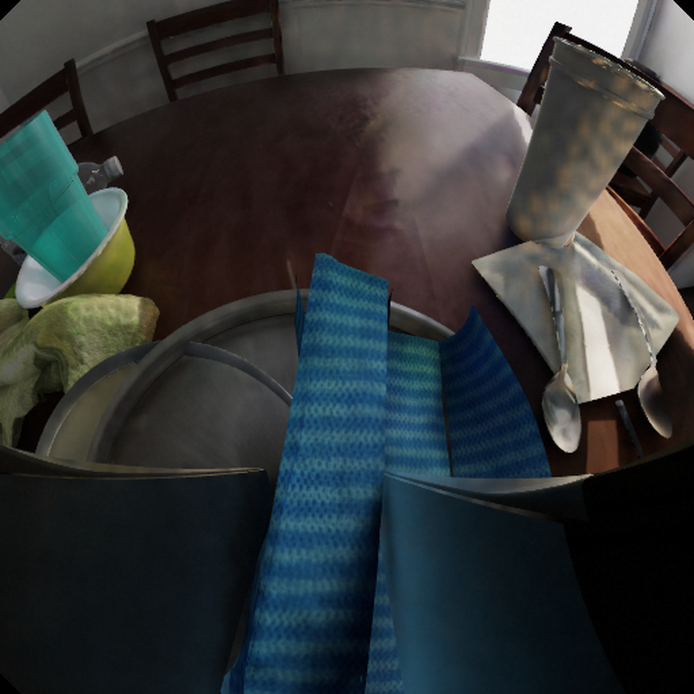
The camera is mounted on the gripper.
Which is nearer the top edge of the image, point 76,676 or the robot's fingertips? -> the robot's fingertips
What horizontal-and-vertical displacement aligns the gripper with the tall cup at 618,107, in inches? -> right: 7.1, up: 6.3
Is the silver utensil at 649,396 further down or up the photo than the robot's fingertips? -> up
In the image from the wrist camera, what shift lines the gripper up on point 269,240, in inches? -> left: 2.3, up: 1.8
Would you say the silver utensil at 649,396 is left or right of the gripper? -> right
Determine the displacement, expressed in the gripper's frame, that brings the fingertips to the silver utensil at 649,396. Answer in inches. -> right: 10.2, down: 1.8, forward: 3.8
